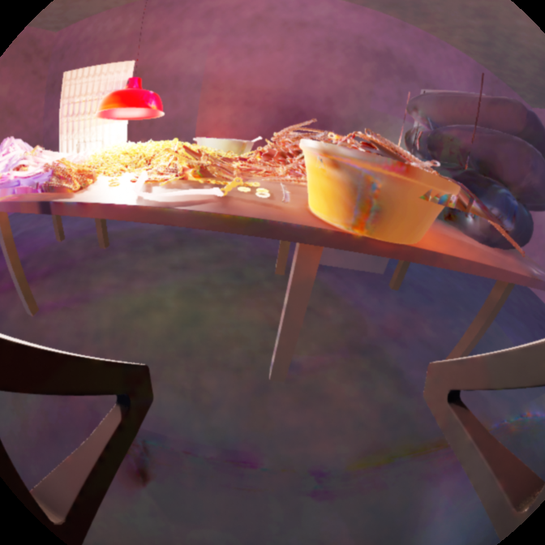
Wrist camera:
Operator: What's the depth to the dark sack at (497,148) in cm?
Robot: 41.0
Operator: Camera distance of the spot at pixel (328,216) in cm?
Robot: 37.4
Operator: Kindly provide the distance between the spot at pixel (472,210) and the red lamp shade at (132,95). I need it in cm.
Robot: 99.7
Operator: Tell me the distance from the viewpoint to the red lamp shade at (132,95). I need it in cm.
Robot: 55.3
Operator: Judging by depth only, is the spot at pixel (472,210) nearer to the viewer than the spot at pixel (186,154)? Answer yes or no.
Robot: yes
